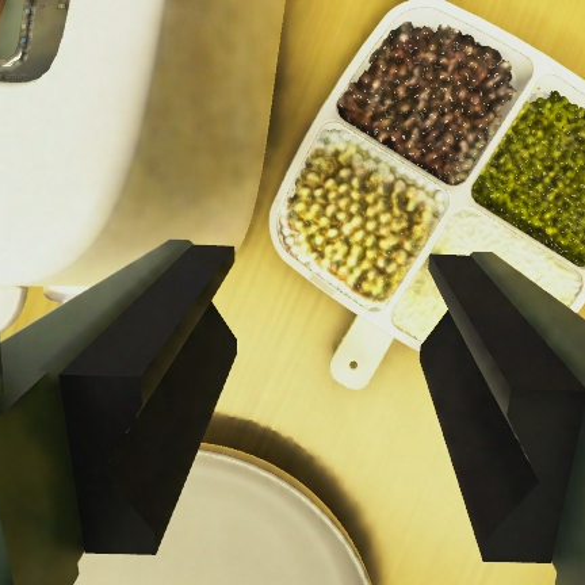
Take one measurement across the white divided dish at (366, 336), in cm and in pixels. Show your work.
Physical size ≈ 19.1 cm
Edge pixels: (340, 382), (548, 56)
Apparent size = √((548 - 340)² + (382 - 56)²) = 387 px
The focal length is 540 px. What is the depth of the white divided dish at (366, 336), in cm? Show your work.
Distance = focal length · physical size / apparent size = 540 · 19.1 / 387 = 26.7 cm
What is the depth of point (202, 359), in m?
0.086
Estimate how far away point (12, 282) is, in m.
0.133
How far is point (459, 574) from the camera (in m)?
0.303
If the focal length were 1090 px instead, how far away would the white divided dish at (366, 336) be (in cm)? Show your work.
Distance = focal length · physical size / apparent size = 1090 · 19.1 / 387 = 53.8 cm
